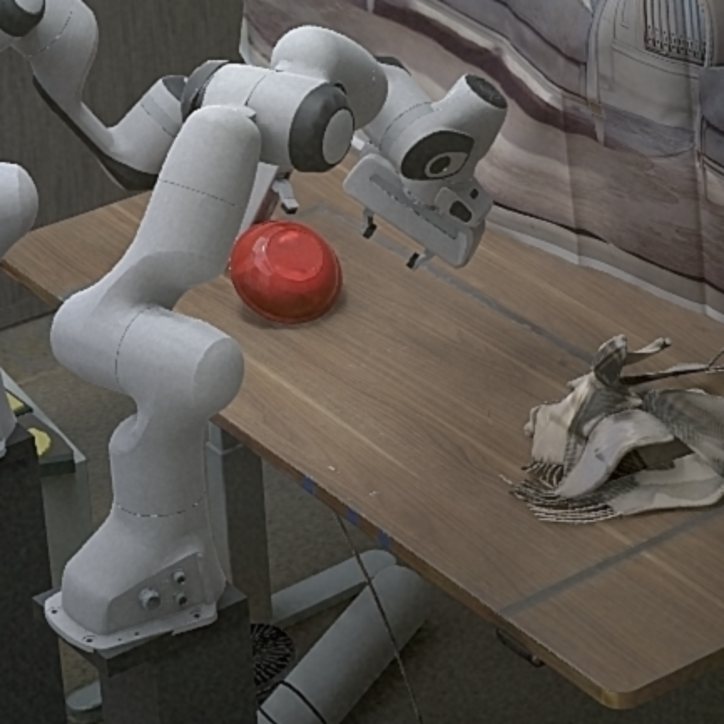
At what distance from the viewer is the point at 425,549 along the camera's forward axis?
389.7cm

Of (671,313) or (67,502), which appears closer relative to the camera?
(671,313)

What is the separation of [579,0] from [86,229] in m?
0.868

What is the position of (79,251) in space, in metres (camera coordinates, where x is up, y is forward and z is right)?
(0.165, 4.645, -0.422)

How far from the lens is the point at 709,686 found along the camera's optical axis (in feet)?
16.705

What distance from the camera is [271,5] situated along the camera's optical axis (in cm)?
501.3

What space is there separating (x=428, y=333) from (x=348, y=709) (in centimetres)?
88.2

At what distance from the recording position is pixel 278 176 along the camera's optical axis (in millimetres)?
4440

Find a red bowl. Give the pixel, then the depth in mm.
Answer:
(280,251), 4400 mm

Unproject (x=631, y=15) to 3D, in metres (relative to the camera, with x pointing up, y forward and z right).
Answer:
(0.467, 4.194, 0.364)

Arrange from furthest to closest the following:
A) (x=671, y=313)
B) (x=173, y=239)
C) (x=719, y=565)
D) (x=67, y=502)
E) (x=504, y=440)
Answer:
(x=67, y=502) > (x=671, y=313) > (x=504, y=440) > (x=719, y=565) > (x=173, y=239)

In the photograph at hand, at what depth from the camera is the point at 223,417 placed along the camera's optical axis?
420.7cm

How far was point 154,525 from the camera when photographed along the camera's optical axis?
369.9 centimetres

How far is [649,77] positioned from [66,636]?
3.753 ft

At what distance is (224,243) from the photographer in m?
3.621

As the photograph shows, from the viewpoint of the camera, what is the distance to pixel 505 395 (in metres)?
4.219

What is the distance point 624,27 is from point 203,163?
2.777 ft

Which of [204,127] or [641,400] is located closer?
[204,127]
